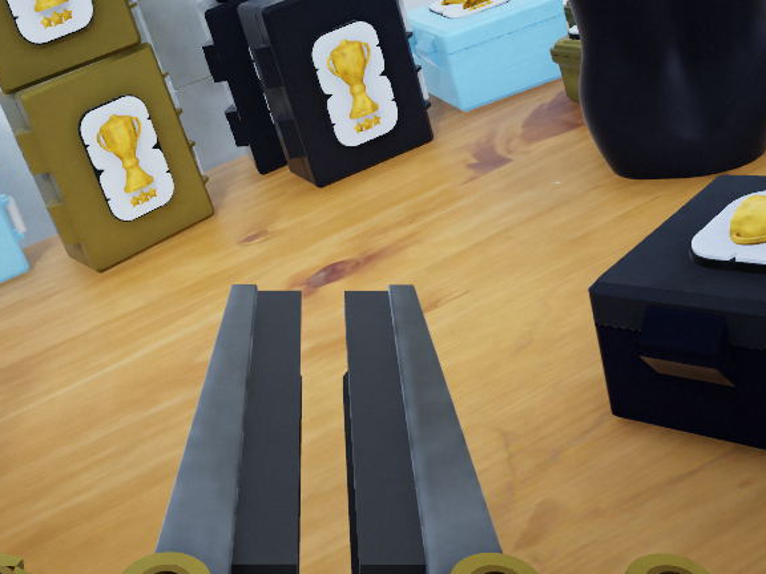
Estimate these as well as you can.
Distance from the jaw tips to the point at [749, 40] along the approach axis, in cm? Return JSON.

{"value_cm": 33.7}

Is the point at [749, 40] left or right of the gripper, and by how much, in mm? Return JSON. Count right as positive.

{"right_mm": 203}

